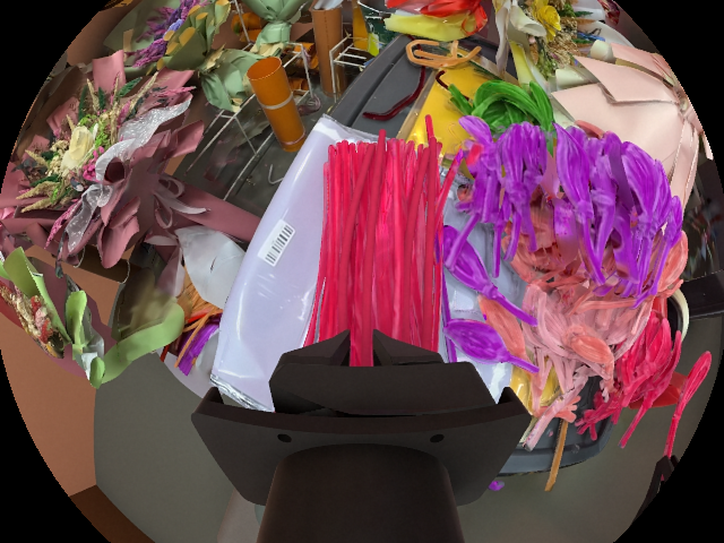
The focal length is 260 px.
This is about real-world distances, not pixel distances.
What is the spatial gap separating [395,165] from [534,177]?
0.123m

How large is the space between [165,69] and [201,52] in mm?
113

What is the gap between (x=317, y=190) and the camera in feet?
0.744

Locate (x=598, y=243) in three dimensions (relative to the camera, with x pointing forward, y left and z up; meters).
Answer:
(0.124, -0.167, 0.020)

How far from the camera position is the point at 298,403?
70mm

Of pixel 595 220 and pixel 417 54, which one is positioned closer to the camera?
pixel 595 220

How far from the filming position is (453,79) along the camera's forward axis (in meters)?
0.290

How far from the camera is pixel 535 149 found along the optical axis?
0.565 ft

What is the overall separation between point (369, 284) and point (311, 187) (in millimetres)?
111

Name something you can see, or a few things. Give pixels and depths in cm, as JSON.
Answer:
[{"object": "light green strip", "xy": [131, 330], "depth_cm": 36.7}, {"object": "mauve wrapped bouquet", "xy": [106, 171], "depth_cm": 20.7}, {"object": "white plastic packaging", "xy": [283, 270], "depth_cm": 20.9}, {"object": "orange tube vase", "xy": [270, 86], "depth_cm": 52.7}, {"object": "pink pipe cleaners", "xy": [398, 294], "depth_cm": 17.4}]

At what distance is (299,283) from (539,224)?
228mm

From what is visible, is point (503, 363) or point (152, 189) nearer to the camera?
point (503, 363)

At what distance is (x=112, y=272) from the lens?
576mm

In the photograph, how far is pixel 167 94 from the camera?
28.8cm

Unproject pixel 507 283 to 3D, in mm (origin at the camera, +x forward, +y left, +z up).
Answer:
(222, -142, -12)

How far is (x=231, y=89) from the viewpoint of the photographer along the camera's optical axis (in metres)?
0.535

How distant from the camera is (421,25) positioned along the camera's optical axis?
0.310 metres
